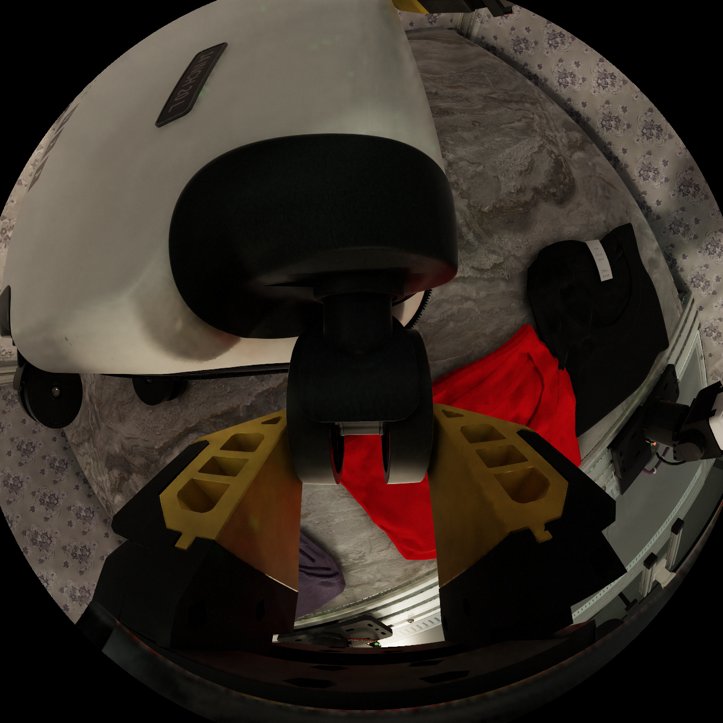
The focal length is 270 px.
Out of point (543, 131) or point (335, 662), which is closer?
point (335, 662)

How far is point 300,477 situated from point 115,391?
38.3 centimetres

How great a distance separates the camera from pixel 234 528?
3.9cm

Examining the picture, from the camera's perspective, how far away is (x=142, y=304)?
0.050 meters

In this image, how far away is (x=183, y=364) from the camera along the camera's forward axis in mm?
73

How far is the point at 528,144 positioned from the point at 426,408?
404 millimetres

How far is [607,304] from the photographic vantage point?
221 millimetres

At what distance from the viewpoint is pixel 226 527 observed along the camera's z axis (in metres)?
0.036

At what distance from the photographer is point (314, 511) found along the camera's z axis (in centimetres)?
26.3

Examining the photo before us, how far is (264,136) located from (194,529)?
0.084m

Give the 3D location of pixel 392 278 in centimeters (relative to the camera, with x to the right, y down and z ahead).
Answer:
(0.8, -2.1, 6.6)

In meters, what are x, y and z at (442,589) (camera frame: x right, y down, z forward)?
(0.025, 0.071, 0.060)

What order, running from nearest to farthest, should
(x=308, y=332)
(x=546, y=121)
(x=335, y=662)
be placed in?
1. (x=335, y=662)
2. (x=308, y=332)
3. (x=546, y=121)

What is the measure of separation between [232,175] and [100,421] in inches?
18.41

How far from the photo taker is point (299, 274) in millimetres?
63

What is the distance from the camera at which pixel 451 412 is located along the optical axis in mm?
81

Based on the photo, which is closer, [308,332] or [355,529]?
[308,332]
